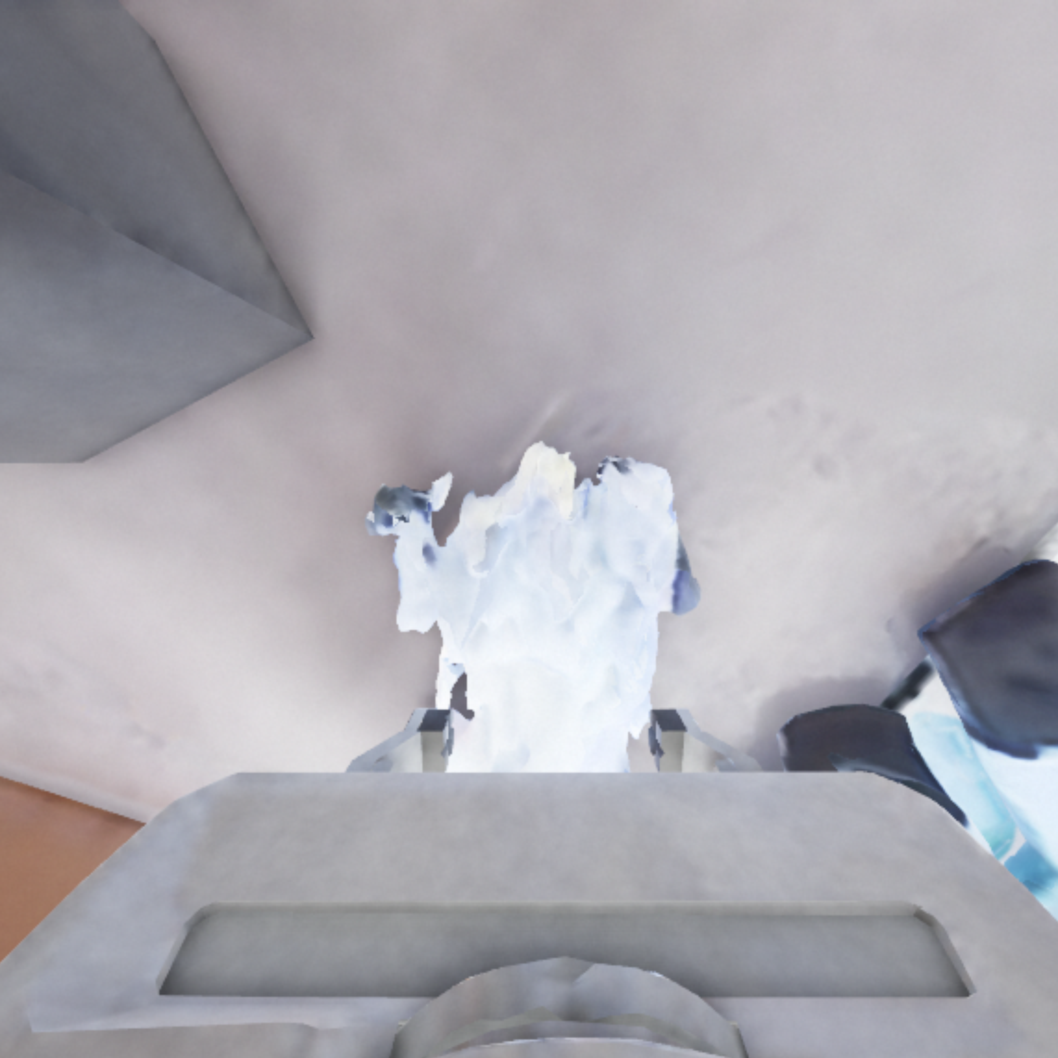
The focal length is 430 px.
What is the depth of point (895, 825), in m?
0.104
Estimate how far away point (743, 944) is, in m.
0.081
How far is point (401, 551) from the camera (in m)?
0.205
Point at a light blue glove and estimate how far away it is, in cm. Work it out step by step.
Pixel: (569, 653)
Opposite edges: (443, 645), (692, 576)
Size in the image = √((692 − 443)² + (645 − 576)²) = 258 px
Physical size ≈ 11.8 cm
Depth = focal length × physical size ÷ size in the image = 430 × 11.8 ÷ 258 = 19.7 cm
